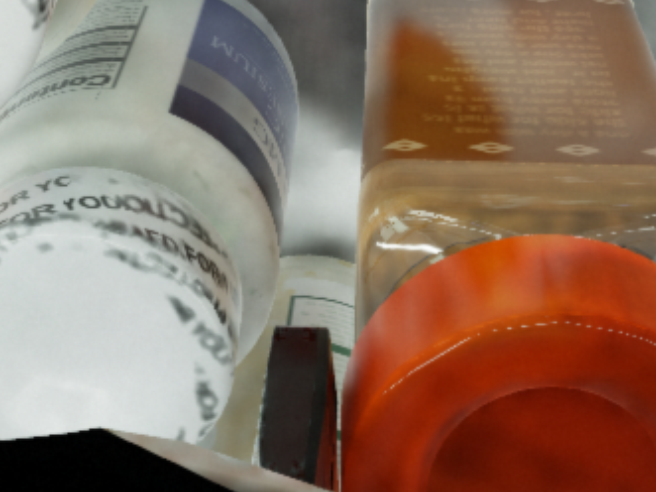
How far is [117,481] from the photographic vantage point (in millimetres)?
19

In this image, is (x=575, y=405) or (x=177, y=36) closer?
(x=575, y=405)

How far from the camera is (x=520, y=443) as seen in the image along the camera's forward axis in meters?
0.151

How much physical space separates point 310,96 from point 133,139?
0.069 m

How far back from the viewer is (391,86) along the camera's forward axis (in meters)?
0.192

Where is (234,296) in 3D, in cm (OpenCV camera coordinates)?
(-1.2, 0.6, 18.6)

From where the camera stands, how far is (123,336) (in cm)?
18.0

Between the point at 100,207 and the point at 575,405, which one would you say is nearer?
the point at 575,405

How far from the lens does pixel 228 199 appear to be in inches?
7.51

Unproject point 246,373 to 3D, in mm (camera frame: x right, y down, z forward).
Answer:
(-13, 20, 232)

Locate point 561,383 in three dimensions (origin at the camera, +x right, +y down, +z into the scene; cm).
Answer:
(2.4, 1.4, 14.7)

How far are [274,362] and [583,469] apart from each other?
0.034m

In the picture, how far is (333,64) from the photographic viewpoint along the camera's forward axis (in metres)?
0.249

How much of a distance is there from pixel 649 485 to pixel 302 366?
0.039 meters

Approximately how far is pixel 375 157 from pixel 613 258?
0.117 ft

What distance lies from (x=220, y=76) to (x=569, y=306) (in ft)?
0.278

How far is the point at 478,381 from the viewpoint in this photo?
5.74 inches

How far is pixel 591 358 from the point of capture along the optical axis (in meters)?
0.144

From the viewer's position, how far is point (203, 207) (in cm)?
19.0

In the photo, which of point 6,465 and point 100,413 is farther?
point 100,413

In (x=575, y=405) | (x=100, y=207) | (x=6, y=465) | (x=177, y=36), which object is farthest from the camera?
(x=177, y=36)

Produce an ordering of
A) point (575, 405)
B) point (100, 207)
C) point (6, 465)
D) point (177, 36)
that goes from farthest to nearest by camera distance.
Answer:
1. point (177, 36)
2. point (100, 207)
3. point (575, 405)
4. point (6, 465)

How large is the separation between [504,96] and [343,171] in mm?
73
